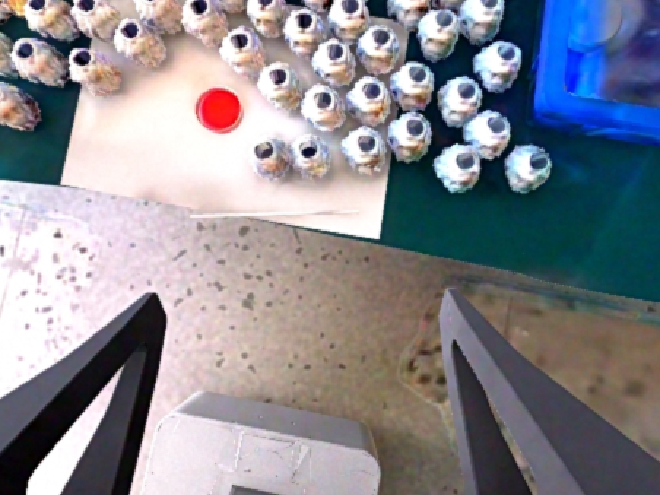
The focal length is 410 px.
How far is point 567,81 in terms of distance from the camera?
0.38 m

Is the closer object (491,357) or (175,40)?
(491,357)

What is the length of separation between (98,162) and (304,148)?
198 millimetres

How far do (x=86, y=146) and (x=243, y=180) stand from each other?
0.15m

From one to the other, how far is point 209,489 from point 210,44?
2.894ft

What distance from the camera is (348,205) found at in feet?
1.28

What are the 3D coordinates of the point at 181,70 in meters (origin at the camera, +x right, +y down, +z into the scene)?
(-0.144, -0.172, 0.403)

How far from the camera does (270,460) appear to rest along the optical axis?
35.19 inches

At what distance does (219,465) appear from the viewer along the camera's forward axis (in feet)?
2.94

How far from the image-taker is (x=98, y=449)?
0.11 m

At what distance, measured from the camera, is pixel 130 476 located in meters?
0.12

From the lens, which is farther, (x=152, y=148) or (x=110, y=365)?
(x=152, y=148)

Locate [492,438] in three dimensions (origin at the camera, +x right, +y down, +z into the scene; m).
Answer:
(0.043, 0.050, 0.109)

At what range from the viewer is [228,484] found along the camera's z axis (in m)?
0.89

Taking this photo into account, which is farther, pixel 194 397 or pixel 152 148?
pixel 194 397

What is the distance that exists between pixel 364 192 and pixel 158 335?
0.29 m

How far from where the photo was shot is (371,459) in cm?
89.3
